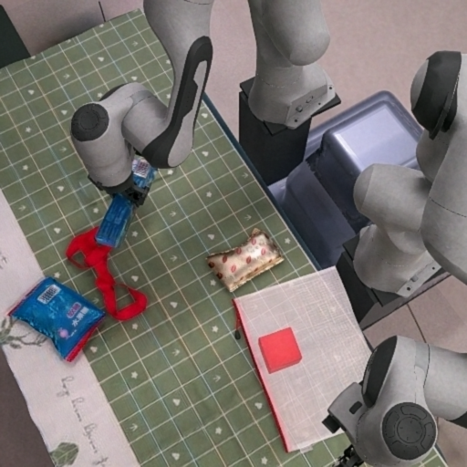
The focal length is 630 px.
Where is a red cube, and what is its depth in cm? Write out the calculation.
Location: (287, 354)
Opposite edges: (273, 332), (286, 367)
Size in pixels = sqrt((286 - 273)^2 + (367 - 332)^2) = 37 px
Real size: about 7.9 cm
Distance from the camera = focal length * real size / size in pixels = 630 * 7.9 / 37 = 134.5 cm
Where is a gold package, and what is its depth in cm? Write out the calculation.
Location: (256, 249)
Opposite edges: (216, 276), (272, 241)
Size in pixels = sqrt((272 - 216)^2 + (276 - 241)^2) = 66 px
Real size: about 15.3 cm
Distance from the camera = focal length * real size / size in pixels = 630 * 15.3 / 66 = 146.0 cm
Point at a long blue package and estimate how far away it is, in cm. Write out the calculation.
Location: (106, 234)
Opposite edges: (104, 216), (128, 227)
Size in pixels = sqrt((128 - 104)^2 + (227 - 216)^2) = 26 px
Real size: about 5.7 cm
Distance from the camera = focal length * real size / size in pixels = 630 * 5.7 / 26 = 138.1 cm
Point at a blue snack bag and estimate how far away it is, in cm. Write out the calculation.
Location: (63, 321)
Opposite edges: (28, 292), (88, 338)
Size in pixels = sqrt((88 - 28)^2 + (338 - 292)^2) = 76 px
Real size: about 17.8 cm
Distance from the camera = focal length * real size / size in pixels = 630 * 17.8 / 76 = 147.6 cm
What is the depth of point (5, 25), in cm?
260.4
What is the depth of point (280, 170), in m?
1.838
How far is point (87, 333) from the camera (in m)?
1.389
